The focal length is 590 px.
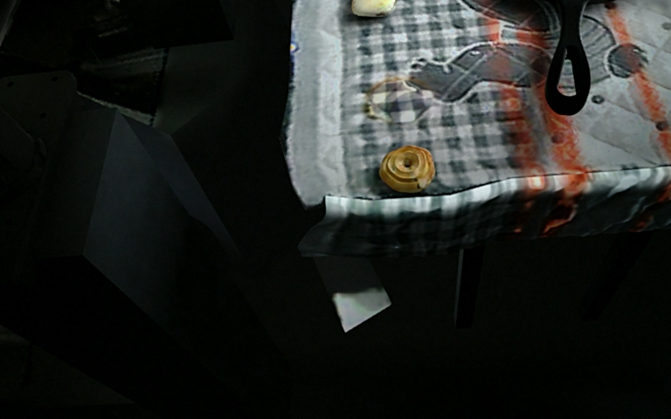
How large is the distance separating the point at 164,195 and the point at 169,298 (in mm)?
102

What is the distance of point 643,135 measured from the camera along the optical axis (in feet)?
1.346

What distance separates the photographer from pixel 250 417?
34.20 inches

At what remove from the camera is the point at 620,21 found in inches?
18.46

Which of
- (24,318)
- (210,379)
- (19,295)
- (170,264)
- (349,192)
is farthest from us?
(210,379)

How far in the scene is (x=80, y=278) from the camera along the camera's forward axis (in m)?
0.458

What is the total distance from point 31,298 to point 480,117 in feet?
1.272

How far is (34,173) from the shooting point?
1.439ft

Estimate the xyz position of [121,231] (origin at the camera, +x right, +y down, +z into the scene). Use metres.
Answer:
(-0.176, 0.018, 0.489)

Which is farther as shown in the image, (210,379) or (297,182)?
(210,379)

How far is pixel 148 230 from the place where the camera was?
539 mm

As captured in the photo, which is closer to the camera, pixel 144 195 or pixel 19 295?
pixel 19 295

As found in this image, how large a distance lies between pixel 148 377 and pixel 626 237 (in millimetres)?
668

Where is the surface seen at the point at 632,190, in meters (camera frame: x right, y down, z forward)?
(0.204, -0.013, 0.406)

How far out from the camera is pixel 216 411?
32.81 inches

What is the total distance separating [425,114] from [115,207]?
25.9 cm

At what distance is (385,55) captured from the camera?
484mm
